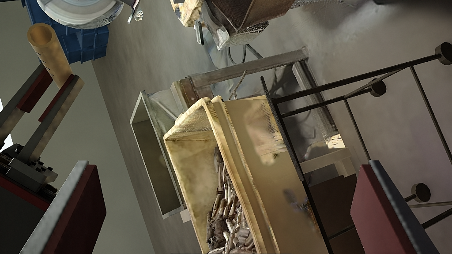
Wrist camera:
My fingers vs the pale yellow-tan tube @ (57,62): how far apart, left to right in centimeters? Reply in plain English.
Answer: Roughly 10.9 centimetres left.
My fingers vs the spot at pixel (18,168): how far apart, left to right in centimeters? Reply in plain English.
Answer: Roughly 14.3 centimetres left.
My fingers vs the spot at pixel (56,75): how far apart, left to right in centimeters? Reply in plain English.
Answer: Roughly 11.9 centimetres left.
My fingers vs the spot at pixel (22,219): how far apart, left to right in centimeters? Reply in plain English.
Answer: Roughly 13.8 centimetres left.
How much does the wrist need to advance for the fingertips to be even with the spot at pixel (18,168) in centimeters? Reply in plain English.
Answer: Estimated 10.4 centimetres.
How much reach is still needed along the approach axis to get level with the pale yellow-tan tube @ (57,62) in centimeters? Reply in plain English.
Answer: Around 12.5 centimetres forward.
Moving forward 9.1 centimetres along where it's aimed, does the hand stay short of the spot at pixel (56,75)? Write 1 for yes and 0 for no.
Answer: 1
